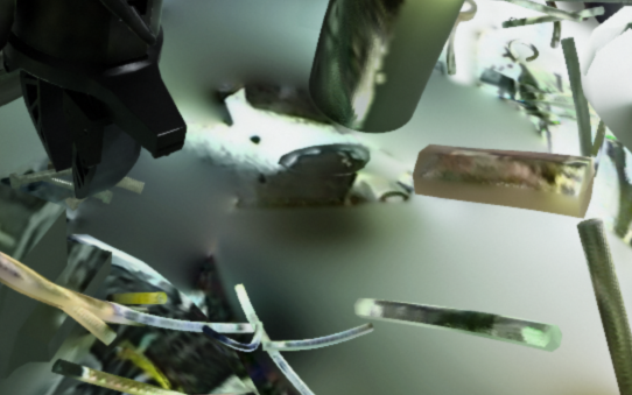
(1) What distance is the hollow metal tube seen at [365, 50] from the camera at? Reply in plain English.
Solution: It's 460 mm away.
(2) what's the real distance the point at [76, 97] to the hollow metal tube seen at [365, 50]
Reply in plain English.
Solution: About 207 mm apart.
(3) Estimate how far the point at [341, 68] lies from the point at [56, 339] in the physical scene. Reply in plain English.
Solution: Looks like 261 mm.
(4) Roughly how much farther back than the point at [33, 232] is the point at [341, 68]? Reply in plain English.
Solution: Estimated 191 mm.
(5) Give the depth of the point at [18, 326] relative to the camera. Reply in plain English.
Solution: Its depth is about 311 mm.
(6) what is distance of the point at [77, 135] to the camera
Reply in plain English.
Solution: Estimated at 328 mm.
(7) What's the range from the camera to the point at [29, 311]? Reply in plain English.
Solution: The camera is 317 mm from the point at [29, 311].
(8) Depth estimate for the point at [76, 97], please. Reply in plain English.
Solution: Close to 320 mm.
